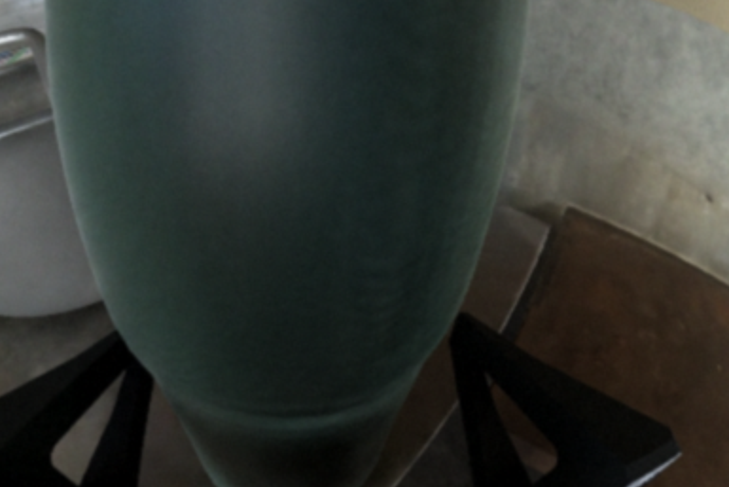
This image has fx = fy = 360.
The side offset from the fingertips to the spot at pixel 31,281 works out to 0.146 m left.
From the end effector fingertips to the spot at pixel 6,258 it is 0.151 m.
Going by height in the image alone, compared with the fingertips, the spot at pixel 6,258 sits higher.
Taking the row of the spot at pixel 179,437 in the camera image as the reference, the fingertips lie above it.
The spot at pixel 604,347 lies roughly 0.432 m from the fingertips.
